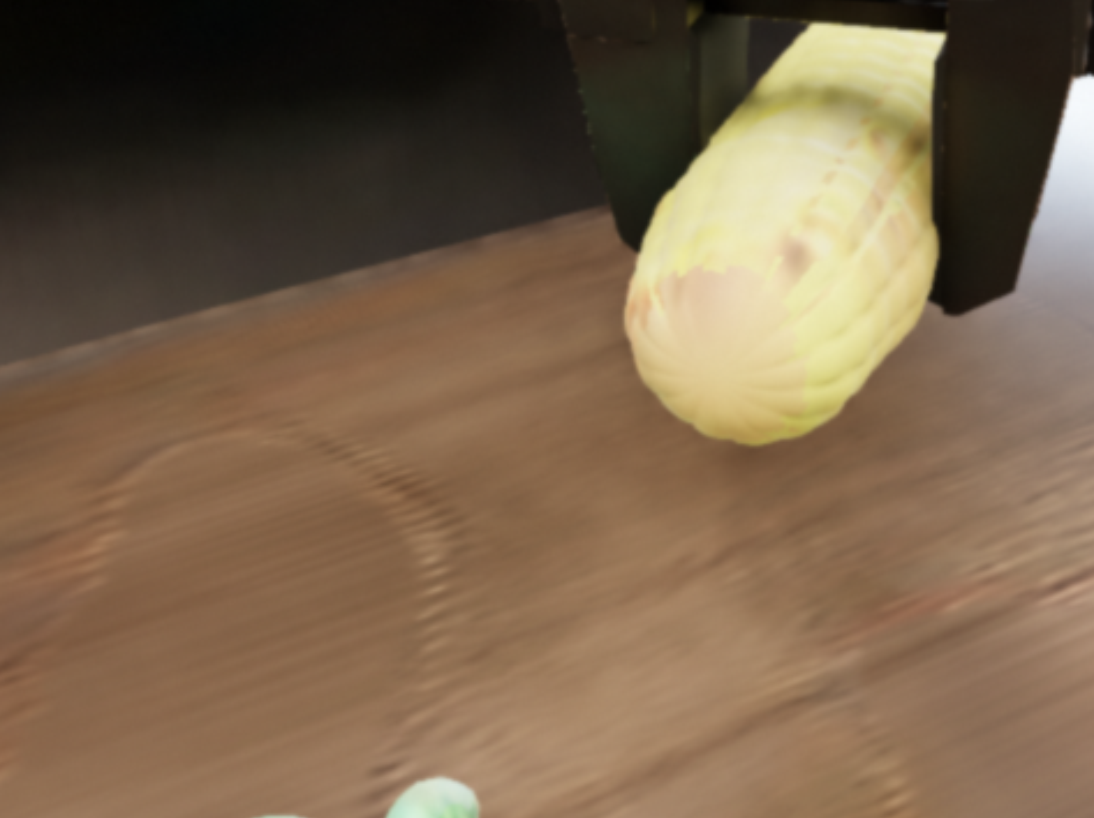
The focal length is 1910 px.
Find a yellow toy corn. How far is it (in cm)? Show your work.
Location: (771, 204)
Opposite edges: (710, 144), (920, 314)
Size in the image = sqrt((920 - 710)^2 + (314 - 144)^2) = 270 px
Physical size: about 3.2 cm
Distance = focal length * physical size / size in the image = 1910 * 3.2 / 270 = 22.6 cm
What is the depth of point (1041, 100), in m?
0.220
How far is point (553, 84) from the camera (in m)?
0.544
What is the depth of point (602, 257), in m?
0.389
